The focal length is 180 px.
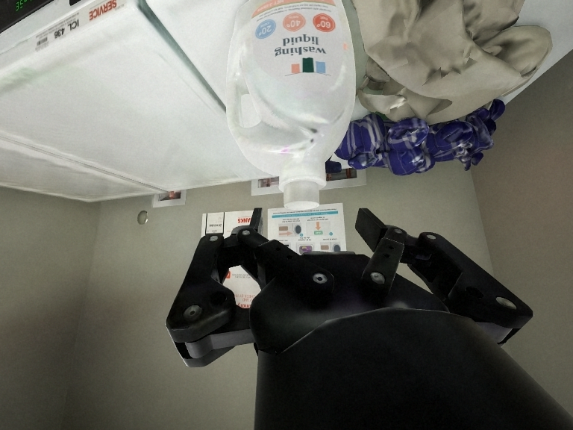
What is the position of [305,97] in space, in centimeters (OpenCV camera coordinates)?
(2.2, -13.5, 20.6)

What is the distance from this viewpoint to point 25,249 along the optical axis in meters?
1.05

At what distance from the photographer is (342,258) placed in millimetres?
97

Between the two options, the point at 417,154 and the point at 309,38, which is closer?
the point at 309,38

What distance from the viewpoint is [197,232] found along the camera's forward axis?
3.672 ft

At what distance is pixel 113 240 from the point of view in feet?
4.25

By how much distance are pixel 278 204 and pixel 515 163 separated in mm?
901

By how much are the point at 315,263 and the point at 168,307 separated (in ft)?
4.36

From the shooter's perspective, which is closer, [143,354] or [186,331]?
[186,331]

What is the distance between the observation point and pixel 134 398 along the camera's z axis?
40.70 inches

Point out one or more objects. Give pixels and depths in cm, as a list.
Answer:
- blue plaid cloth [430, 146]: 43.9 cm
- laundry detergent bottle [301, 81]: 20.9 cm

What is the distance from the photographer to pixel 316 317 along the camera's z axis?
0.07 meters

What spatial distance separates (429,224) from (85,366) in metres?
2.18

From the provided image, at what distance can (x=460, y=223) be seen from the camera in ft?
2.53

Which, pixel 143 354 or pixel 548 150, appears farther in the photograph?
pixel 143 354

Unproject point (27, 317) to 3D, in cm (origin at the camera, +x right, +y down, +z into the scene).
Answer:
(-150.2, 59.6, 104.6)

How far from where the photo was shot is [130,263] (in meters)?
1.22

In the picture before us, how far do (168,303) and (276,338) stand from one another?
1339mm
